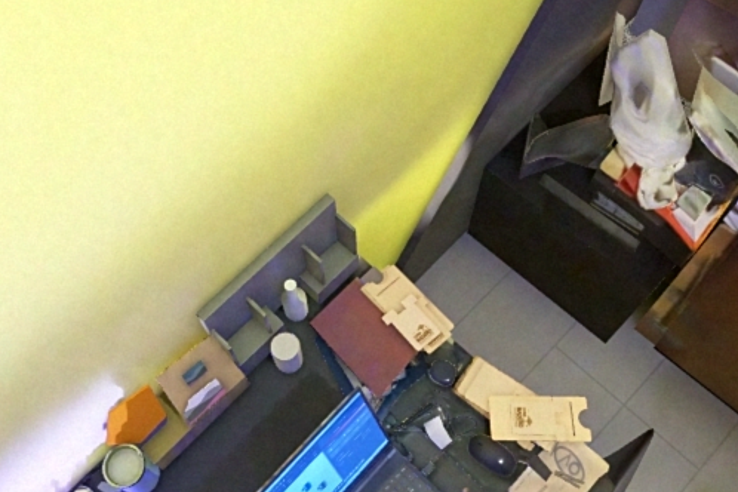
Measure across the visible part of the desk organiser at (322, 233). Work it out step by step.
True size ≈ 37.0 cm
Edge pixels: (220, 345), (351, 225)
Size in pixels = √((351 - 220)² + (345 - 225)²) = 178 px
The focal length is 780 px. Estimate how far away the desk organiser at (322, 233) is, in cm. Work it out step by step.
Distance = focal length · true size / size in pixels = 780 · 37.0 / 178 = 162.1 cm
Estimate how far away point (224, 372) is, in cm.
161.0
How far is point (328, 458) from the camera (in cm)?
147.4
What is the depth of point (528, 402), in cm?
159.8
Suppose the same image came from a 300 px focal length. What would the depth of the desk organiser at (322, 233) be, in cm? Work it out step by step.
Distance = focal length · true size / size in pixels = 300 · 37.0 / 178 = 62.4 cm
